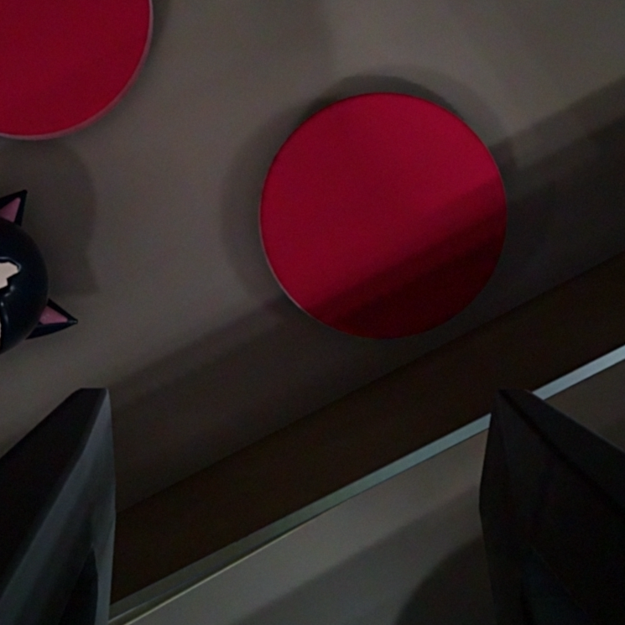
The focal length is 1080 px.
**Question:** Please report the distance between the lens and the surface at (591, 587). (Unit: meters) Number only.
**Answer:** 0.077

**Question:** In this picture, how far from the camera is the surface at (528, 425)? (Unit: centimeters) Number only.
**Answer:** 9.0

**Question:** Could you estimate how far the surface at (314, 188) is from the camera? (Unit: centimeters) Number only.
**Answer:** 19.6

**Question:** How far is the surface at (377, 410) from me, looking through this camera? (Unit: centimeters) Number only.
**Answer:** 18.6

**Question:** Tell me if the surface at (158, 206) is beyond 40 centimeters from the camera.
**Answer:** No.

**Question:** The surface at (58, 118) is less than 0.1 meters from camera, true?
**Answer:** No.

